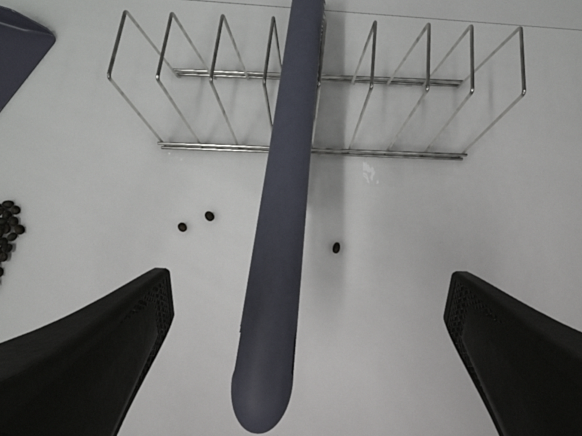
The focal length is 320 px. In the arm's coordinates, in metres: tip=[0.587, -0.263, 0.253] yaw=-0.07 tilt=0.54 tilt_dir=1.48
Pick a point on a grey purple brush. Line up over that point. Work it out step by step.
Grey purple brush: at (263, 351)
Spot straight below the gripper: (302, 276)
Gap right in the image ≈ -0.020 m
Gap up in the image ≈ -0.029 m
Image right, in the arm's axes = (cos(yaw), sin(yaw)) = (cos(-0.07), sin(-0.07)) = (0.998, -0.070)
Image up, in the arm's axes = (-sin(yaw), cos(yaw)) = (0.070, 0.998)
Move = gap right × image right + gap up × image up = -0.020 × (0.998, -0.070) + (-0.029) × (0.070, 0.998) = (-0.022, -0.028) m
New position = tip + move = (0.587, -0.263) + (-0.022, -0.028) = (0.565, -0.291) m
Length of the move = √((-0.022)² + (-0.028)²) = 0.036 m
Lined up already (within 0.02 m)? 0.036 ≥ 0.02, so no
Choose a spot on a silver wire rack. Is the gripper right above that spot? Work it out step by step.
Silver wire rack: at (472, 57)
Spot straight below the gripper: (302, 276)
Gap right in the image ≈ 0.117 m
Gap up in the image ≈ 0.156 m
Image right, in the arm's axes = (cos(yaw), sin(yaw)) = (cos(-0.07), sin(-0.07)) = (0.998, -0.070)
Image up, in the arm's axes = (-sin(yaw), cos(yaw)) = (0.070, 0.998)
Move = gap right × image right + gap up × image up = 0.117 × (0.998, -0.070) + 0.156 × (0.070, 0.998) = (0.128, 0.147) m
New position = tip + move = (0.587, -0.263) + (0.128, 0.147) = (0.715, -0.116) m
Length of the move = √(0.128² + 0.147²) = 0.195 m
Lined up (within 0.02 m)? 0.195 ≥ 0.02, so no
